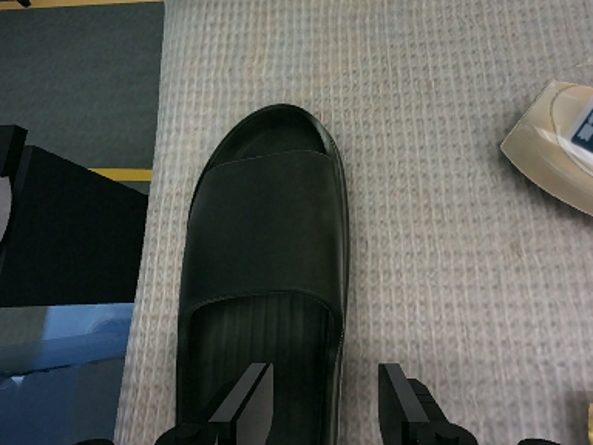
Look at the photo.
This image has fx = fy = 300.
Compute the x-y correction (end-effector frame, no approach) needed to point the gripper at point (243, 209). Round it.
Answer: left 5 cm / up 7 cm
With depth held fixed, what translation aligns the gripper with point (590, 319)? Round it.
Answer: right 16 cm / up 0 cm
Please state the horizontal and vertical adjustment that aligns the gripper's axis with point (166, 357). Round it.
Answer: left 12 cm / down 3 cm
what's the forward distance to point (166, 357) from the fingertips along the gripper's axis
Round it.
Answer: approx. 11 cm
